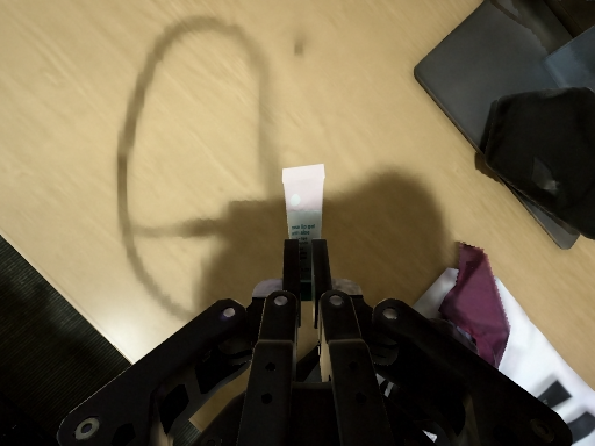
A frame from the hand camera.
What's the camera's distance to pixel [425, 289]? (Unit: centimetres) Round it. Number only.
30
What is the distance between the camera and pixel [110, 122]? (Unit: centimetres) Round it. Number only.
26
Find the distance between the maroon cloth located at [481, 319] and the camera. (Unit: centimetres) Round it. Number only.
28
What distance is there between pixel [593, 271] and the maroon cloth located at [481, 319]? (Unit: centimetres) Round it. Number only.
18
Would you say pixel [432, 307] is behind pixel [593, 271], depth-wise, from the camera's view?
No.
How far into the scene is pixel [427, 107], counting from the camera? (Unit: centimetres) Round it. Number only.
33
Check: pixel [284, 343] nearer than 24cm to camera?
Yes.
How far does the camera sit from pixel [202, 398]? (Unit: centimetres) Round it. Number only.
11
